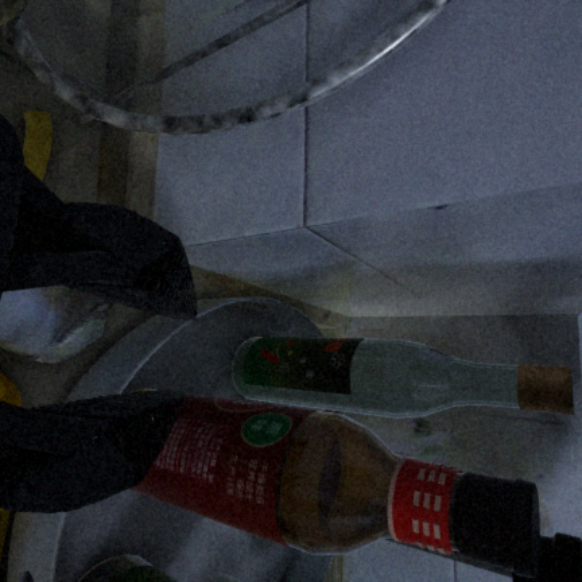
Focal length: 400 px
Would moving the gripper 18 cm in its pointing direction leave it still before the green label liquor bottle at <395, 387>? no
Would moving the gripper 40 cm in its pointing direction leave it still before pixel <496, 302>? no
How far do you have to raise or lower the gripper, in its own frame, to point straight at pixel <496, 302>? up by 4.8 cm
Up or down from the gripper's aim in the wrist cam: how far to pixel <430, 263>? up by 5.6 cm
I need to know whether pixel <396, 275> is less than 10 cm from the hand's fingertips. no
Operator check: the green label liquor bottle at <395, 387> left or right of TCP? right
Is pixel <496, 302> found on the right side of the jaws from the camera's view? yes
